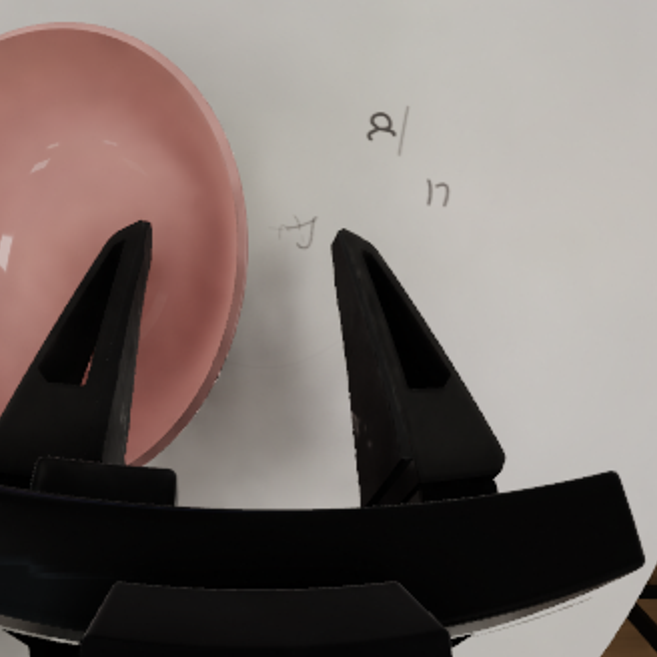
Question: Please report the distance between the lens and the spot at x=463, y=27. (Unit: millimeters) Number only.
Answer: 180

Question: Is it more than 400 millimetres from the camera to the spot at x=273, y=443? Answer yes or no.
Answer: No.

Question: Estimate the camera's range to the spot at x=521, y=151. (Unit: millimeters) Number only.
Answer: 184

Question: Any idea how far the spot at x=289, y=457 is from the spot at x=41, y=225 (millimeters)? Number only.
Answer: 145

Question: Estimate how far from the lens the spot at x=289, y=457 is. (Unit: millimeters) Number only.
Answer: 191

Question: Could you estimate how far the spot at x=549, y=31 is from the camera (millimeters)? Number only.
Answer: 181

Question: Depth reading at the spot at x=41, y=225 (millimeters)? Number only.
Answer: 175

